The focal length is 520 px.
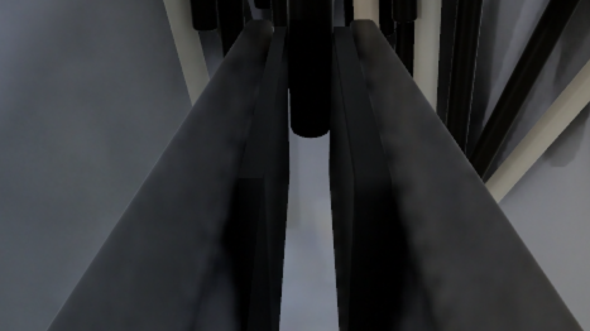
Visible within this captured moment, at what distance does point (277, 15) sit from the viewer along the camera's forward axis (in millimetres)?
140

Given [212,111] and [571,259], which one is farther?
[571,259]

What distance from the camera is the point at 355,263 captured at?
1.78 inches

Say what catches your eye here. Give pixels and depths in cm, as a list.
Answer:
- light chopstick (565, 109): 14.7 cm
- black chopstick (537, 56): 14.2 cm

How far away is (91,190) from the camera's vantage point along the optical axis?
0.214 metres

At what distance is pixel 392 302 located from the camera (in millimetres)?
42

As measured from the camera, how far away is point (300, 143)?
0.185 metres

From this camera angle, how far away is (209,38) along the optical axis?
0.173 metres

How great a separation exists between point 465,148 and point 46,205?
0.560ft

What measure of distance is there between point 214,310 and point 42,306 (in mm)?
257

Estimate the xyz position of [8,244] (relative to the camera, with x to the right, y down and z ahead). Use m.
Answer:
(-0.129, 0.036, 0.238)

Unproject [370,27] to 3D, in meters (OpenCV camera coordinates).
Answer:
(0.012, -0.022, 0.081)

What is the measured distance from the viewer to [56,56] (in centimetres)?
18.7

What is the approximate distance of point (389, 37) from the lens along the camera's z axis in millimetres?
161

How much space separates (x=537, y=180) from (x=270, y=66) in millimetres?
138

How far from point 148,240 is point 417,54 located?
0.436ft

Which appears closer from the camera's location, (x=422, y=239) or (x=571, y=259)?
(x=422, y=239)

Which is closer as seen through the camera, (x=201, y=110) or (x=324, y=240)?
(x=201, y=110)
